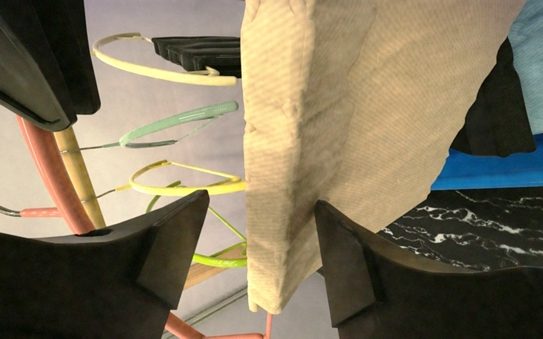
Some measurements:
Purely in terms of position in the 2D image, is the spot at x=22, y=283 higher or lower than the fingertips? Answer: lower
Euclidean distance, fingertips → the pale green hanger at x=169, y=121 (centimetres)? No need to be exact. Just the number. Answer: 17
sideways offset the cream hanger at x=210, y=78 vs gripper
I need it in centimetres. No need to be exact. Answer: 8 to the left
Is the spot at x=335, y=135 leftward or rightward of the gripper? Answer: right
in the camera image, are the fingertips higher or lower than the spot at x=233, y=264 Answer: higher
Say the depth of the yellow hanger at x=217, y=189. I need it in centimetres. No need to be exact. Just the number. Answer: 29
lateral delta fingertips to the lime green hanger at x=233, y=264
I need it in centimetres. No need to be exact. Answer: 4 to the left
